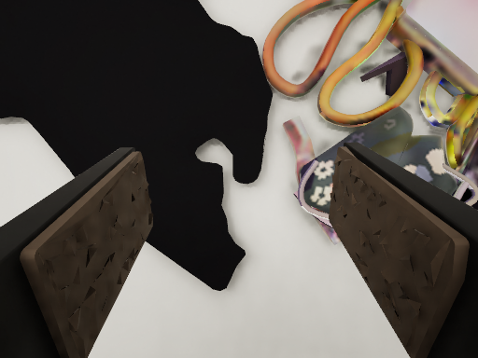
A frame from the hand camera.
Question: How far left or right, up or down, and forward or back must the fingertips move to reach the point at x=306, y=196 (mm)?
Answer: 47 mm right; 50 mm down; 90 mm forward

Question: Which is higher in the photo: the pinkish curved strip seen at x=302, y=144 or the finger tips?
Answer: the pinkish curved strip seen at x=302, y=144

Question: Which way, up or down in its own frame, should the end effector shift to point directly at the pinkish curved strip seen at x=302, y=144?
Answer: down

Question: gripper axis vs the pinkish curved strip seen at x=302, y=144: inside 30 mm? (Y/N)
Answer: N

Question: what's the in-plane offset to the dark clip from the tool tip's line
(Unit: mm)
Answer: 120 mm right; 29 mm up

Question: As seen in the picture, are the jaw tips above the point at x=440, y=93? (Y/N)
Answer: N

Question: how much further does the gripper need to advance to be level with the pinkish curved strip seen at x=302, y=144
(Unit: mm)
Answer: 119 mm

